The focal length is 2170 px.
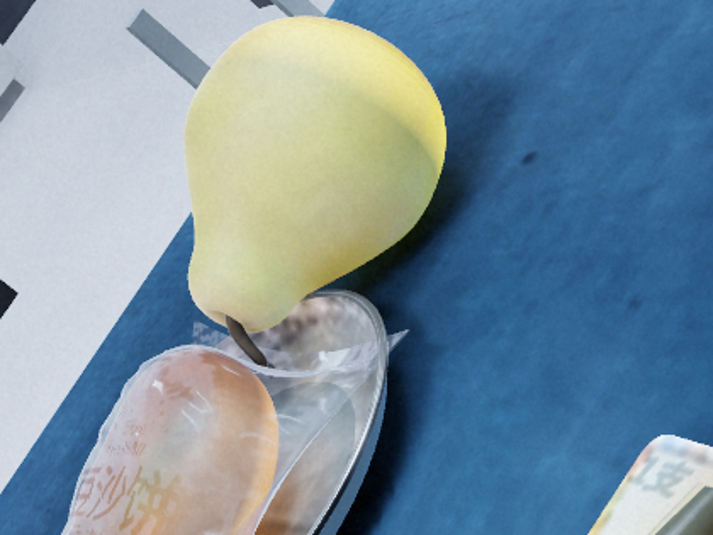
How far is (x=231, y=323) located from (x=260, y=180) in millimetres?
42

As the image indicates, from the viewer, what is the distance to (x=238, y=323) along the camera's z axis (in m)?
0.592

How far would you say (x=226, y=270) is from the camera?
583 millimetres

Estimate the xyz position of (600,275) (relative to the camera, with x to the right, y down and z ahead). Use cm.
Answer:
(5.7, 0.2, 51.6)

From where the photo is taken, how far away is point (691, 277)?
0.485 m

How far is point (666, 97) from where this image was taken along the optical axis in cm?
54.9

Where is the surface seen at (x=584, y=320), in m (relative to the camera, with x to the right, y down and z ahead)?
(0.053, 0.012, 0.508)

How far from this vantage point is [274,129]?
57.1 centimetres

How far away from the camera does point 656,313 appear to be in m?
0.486

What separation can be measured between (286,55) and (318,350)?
0.082 m

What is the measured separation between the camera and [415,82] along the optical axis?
0.588 metres

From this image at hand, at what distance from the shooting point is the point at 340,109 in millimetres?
571

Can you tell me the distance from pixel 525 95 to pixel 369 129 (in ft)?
0.201
